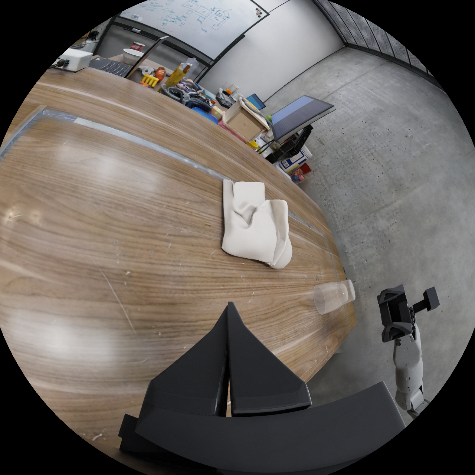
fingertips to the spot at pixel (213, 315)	4.9 in
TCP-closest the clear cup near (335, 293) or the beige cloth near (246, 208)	The beige cloth
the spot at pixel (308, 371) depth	11.4 in
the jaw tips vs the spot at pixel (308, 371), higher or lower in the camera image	Higher
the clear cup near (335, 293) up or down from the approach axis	Down
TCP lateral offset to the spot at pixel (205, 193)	Left: 2.0 in
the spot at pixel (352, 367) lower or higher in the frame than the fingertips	Lower
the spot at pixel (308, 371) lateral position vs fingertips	Right: 6.5 in
